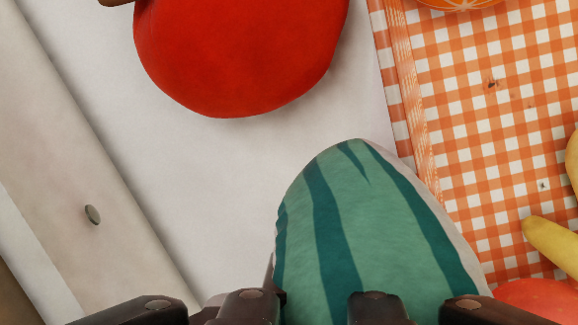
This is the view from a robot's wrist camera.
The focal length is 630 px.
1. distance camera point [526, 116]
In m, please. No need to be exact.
around 0.27 meters
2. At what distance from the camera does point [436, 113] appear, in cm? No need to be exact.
around 27 centimeters
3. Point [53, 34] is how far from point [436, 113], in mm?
around 169 millimeters
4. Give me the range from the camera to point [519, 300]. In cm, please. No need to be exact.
around 24 centimeters
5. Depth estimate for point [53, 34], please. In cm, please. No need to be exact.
around 28 centimeters
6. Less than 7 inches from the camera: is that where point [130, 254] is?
no
